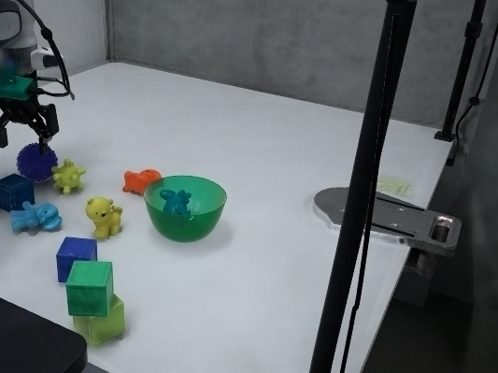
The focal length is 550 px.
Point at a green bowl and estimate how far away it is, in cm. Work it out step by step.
Position in the image: (194, 224)
Edge pixels: (146, 209), (223, 209)
Apparent size = 223 - 146 = 77 px
Actual size ~ 13.5 cm
Distance = focal length * actual size / apparent size = 550 * 13.5 / 77 = 96.4 cm
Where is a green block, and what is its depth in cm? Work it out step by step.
Position in the image: (81, 295)
Edge pixels: (89, 261), (89, 315)
Apparent size = 315 - 261 = 54 px
Actual size ~ 7.4 cm
Distance = focal length * actual size / apparent size = 550 * 7.4 / 54 = 75.4 cm
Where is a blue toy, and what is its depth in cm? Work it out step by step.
Position in the image: (20, 221)
Edge pixels: (11, 217), (58, 213)
Apparent size = sqrt((58 - 11)**2 + (217 - 213)**2) = 47 px
Actual size ~ 8.4 cm
Distance = focal length * actual size / apparent size = 550 * 8.4 / 47 = 98.3 cm
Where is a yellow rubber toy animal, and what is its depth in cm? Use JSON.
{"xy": [107, 225], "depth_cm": 101.0}
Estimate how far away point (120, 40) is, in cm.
202.1
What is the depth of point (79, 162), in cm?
129.5
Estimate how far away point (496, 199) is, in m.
1.693
